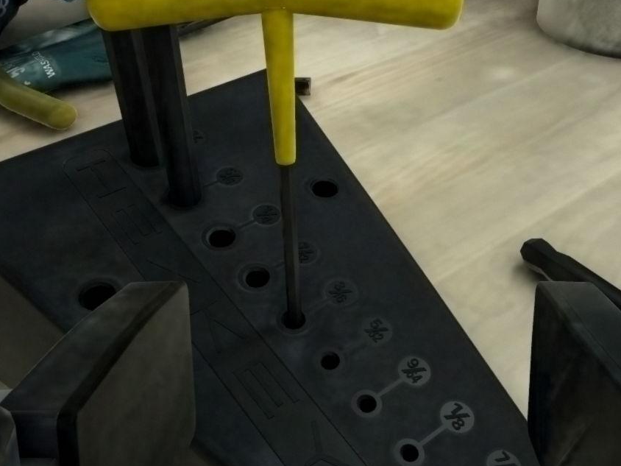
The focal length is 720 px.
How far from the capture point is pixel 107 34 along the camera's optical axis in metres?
0.21

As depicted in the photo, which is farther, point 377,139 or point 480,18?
point 480,18

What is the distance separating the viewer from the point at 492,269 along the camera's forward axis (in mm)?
253

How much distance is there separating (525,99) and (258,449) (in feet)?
0.79

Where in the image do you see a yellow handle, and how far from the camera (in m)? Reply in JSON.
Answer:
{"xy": [18, 101], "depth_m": 0.347}

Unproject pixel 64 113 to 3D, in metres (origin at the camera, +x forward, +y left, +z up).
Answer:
(0.338, 0.112, 0.055)

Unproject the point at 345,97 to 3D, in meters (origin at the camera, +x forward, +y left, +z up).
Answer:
(0.357, -0.017, 0.067)

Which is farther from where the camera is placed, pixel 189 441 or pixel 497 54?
pixel 497 54

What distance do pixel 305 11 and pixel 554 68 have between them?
257mm

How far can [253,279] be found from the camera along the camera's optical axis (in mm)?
211

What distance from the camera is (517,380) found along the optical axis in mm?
213

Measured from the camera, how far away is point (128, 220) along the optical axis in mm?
219

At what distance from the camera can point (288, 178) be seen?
17.5cm

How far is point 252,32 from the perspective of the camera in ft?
1.39

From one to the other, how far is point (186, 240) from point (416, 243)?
0.09 metres

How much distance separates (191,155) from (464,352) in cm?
9.7

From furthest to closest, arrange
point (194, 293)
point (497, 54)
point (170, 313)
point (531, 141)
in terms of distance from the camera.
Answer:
1. point (497, 54)
2. point (531, 141)
3. point (194, 293)
4. point (170, 313)

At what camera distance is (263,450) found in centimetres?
17.1
